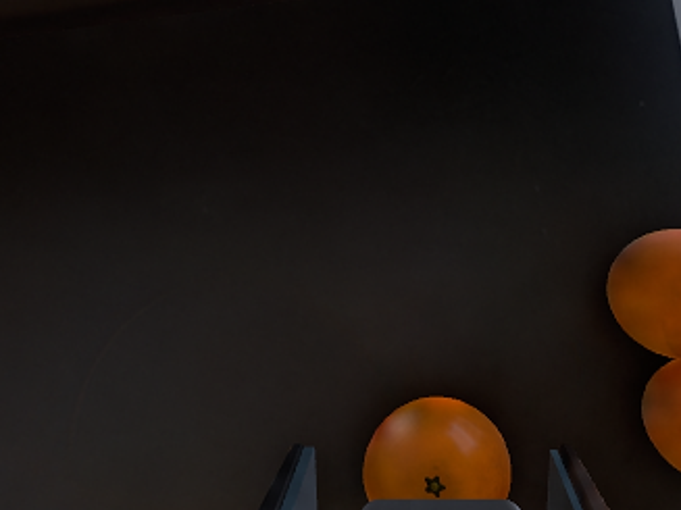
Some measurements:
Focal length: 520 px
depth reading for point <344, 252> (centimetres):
20
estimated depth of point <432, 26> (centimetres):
20
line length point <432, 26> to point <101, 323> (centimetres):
17
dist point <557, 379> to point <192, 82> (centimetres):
18
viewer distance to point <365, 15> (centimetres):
20
